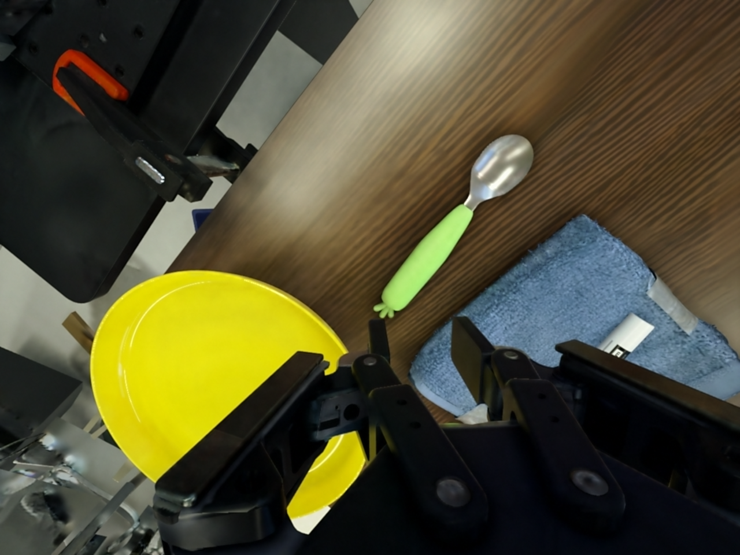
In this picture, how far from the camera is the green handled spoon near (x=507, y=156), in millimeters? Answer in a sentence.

Measured from the camera, the green handled spoon near (x=507, y=156) is 236 millimeters away.

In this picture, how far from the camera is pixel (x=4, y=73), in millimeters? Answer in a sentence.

Measured from the camera, pixel (x=4, y=73) is 241 millimeters away.

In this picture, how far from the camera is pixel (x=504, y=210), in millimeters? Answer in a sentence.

Measured from the camera, pixel (x=504, y=210) is 252 millimeters away.

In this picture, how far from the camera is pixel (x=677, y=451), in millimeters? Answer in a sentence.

Measured from the camera, pixel (x=677, y=451) is 100 millimeters away.

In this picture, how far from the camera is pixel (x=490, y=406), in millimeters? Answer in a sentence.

Measured from the camera, pixel (x=490, y=406) is 128 millimeters away.

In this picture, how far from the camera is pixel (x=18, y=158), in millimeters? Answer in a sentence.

Measured from the camera, pixel (x=18, y=158) is 259 millimeters away.

